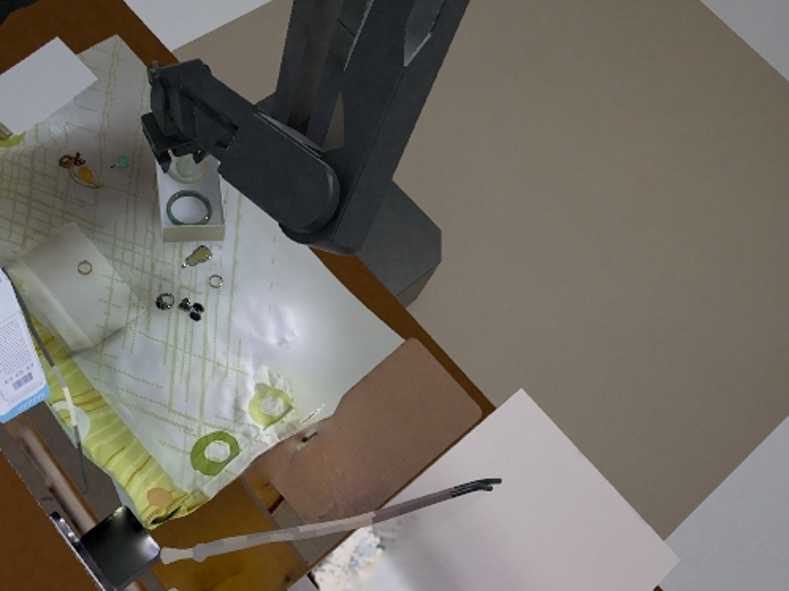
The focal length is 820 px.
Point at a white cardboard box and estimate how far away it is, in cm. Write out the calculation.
Location: (168, 187)
Endpoints: (160, 202), (223, 196)
Size in pixels = √((223 - 160)² + (202 - 196)²) = 63 px
Physical size ≈ 10.2 cm
Distance from the camera = focal length × physical size / size in pixels = 820 × 10.2 / 63 = 132.8 cm
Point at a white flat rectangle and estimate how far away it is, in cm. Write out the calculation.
Location: (19, 100)
Endpoints: (16, 61), (51, 112)
Size in pixels = √((51 - 16)² + (112 - 61)²) = 62 px
Physical size ≈ 9.2 cm
Distance from the camera = focal length × physical size / size in pixels = 820 × 9.2 / 62 = 121.7 cm
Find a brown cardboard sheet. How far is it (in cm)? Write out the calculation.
Location: (411, 396)
Endpoints: (269, 522), (451, 376)
Size in pixels = √((451 - 269)² + (522 - 376)²) = 233 px
Physical size ≈ 35.6 cm
Distance from the camera = focal length × physical size / size in pixels = 820 × 35.6 / 233 = 125.3 cm
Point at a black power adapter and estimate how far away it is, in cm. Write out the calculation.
Location: (125, 553)
Endpoints: (101, 520), (142, 575)
Size in pixels = √((142 - 101)² + (575 - 520)²) = 69 px
Physical size ≈ 6.8 cm
Distance from the camera = focal length × physical size / size in pixels = 820 × 6.8 / 69 = 80.8 cm
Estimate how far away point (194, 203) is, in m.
1.318
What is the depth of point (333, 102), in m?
1.408
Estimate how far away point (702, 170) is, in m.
2.481
